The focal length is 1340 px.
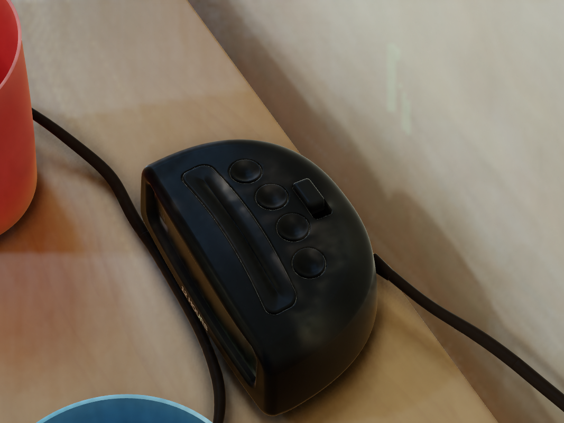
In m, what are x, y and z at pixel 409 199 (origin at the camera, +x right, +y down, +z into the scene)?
(0.049, -0.005, 0.512)

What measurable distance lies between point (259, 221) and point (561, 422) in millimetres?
131

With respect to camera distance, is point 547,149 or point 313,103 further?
point 313,103

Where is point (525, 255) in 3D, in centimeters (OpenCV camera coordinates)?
(8.0, 1.4, 43.8)

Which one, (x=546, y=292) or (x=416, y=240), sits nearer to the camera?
(x=546, y=292)

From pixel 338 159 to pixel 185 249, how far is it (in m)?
0.116

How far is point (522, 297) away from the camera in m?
0.456

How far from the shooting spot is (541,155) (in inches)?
15.46

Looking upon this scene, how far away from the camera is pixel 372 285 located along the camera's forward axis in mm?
461

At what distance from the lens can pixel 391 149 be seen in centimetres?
50.4

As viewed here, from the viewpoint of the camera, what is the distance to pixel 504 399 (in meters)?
0.522

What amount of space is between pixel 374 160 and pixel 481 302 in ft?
0.240

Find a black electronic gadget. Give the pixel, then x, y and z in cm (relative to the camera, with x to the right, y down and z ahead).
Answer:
(243, 237), at (-1.3, 0.9, 45.8)

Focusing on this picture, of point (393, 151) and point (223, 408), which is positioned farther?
point (393, 151)

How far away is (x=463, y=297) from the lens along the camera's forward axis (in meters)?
0.509

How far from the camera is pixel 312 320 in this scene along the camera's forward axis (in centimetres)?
44.2

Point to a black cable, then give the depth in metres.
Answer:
(192, 320), 0.481 metres

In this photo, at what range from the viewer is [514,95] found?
390mm

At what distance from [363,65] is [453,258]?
8.0 centimetres
